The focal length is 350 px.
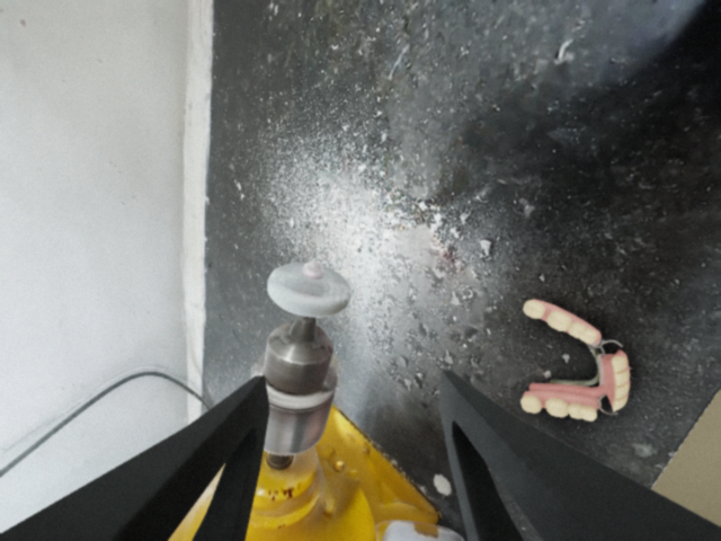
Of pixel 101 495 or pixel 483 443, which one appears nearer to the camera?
pixel 101 495

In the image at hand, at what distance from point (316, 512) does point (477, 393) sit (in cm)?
15.0

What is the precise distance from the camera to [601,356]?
16.6 cm

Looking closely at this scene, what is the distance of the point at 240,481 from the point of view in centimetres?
9.0

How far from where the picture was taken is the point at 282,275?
137 millimetres

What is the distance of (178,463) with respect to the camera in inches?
2.39

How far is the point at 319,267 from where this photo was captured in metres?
0.139

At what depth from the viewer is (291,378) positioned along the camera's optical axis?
0.479 feet

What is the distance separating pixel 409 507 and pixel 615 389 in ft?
0.595

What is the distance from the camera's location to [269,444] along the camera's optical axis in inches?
6.13

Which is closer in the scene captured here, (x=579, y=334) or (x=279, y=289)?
(x=279, y=289)

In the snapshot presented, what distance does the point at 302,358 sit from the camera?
144 millimetres

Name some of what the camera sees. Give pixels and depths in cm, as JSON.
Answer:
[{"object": "partial denture", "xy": [614, 365], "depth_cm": 15.4}, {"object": "power cord", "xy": [188, 390], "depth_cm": 52.0}, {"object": "grey polishing wheel", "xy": [301, 286], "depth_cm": 13.2}]

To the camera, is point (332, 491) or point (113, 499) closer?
point (113, 499)

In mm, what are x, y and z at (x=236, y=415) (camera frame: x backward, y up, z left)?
(-83, -34, 29)

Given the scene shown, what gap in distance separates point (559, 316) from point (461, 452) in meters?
0.106

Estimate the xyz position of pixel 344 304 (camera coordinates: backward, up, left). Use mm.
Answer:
(-137, -13, 6)

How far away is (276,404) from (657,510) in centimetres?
12.6
